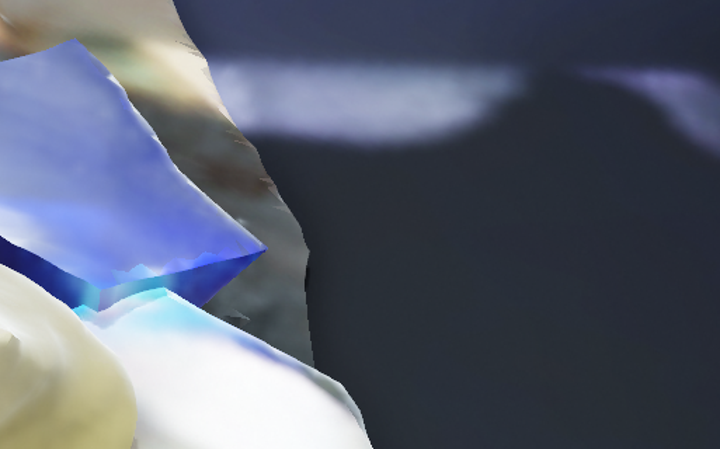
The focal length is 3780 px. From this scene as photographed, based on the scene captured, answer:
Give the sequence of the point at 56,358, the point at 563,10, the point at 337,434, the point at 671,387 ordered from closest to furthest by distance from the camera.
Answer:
the point at 56,358
the point at 337,434
the point at 671,387
the point at 563,10

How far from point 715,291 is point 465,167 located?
51 mm

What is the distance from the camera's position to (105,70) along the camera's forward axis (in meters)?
0.633

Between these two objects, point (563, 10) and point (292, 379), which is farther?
point (563, 10)

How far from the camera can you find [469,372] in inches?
26.10

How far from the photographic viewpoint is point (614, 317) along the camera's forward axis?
0.669 metres

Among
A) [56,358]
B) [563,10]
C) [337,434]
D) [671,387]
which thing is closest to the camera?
[56,358]

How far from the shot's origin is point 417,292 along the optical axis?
26.46 inches

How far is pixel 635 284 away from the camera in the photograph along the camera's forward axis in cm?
67.3

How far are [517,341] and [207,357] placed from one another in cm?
7.8

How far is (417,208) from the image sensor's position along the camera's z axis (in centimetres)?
68.2

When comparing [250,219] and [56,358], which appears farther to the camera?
[250,219]

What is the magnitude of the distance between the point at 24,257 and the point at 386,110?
112 mm

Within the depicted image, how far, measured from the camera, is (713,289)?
0.672m

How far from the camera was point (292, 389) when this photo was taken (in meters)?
0.614

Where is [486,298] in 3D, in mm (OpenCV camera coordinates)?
(22, 13, 671)

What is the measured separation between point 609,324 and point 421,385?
1.40 inches

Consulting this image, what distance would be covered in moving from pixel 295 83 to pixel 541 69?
4.5cm

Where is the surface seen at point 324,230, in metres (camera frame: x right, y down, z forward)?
(-0.006, 0.001, 0.679)

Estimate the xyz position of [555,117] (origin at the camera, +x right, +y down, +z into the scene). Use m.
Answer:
(0.036, -0.020, 0.693)

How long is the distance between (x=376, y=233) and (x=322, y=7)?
2.02 inches

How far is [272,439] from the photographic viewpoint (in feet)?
1.983

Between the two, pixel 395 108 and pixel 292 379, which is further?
pixel 395 108
